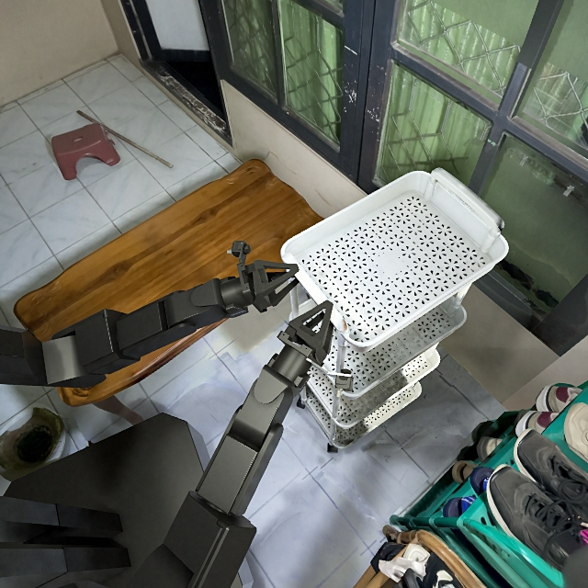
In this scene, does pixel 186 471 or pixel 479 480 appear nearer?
pixel 479 480

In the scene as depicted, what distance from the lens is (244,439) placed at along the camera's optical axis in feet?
2.367

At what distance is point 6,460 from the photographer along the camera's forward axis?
63.47 inches

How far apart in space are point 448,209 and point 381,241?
159 millimetres

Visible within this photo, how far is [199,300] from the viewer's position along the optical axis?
0.811 meters

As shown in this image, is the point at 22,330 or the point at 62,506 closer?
the point at 22,330

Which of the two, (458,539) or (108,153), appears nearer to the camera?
(458,539)

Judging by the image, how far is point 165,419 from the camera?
4.709ft

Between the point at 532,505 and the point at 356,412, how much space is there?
0.554 meters

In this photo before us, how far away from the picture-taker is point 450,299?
1.138 m

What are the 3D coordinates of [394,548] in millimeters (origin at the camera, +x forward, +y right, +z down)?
(1164, 259, 657)

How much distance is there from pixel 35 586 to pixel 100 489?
0.429 meters

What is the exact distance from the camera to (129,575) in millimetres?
1230

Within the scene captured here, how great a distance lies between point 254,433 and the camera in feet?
2.317

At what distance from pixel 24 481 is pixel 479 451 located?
1353 mm

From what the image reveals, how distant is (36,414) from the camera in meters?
1.669

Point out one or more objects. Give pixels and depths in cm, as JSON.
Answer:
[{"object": "dark grey sneaker", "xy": [560, 561], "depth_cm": 81.3}, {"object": "red plastic step stool", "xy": [98, 143], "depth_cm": 225.6}]

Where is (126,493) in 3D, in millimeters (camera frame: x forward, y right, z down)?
(1333, -495, 590)
